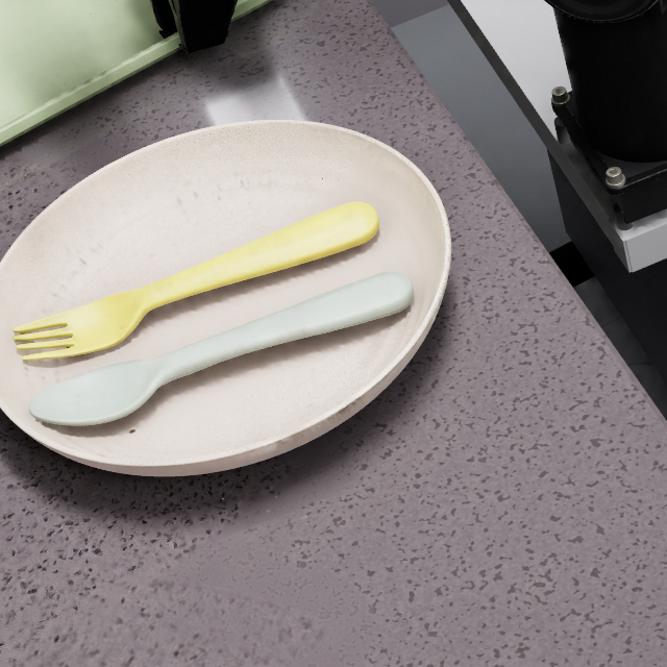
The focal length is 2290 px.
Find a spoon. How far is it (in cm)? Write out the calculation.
Position in the image: (93, 401)
Edges: (35, 417), (413, 290)
Apparent size = √((413 - 35)² + (417 - 290)²) = 399 px
Actual size ≈ 15.7 cm
Depth = focal length × actual size / apparent size = 2290 × 15.7 / 399 = 90.1 cm
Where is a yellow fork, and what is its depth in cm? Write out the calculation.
Position in the image: (87, 328)
Edges: (28, 350), (378, 218)
Apparent size = √((378 - 28)² + (350 - 218)²) = 374 px
Actual size ≈ 15.2 cm
Depth = focal length × actual size / apparent size = 2290 × 15.2 / 374 = 93.1 cm
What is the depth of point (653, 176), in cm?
104.7
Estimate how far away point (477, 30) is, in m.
1.211
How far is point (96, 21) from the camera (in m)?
1.111
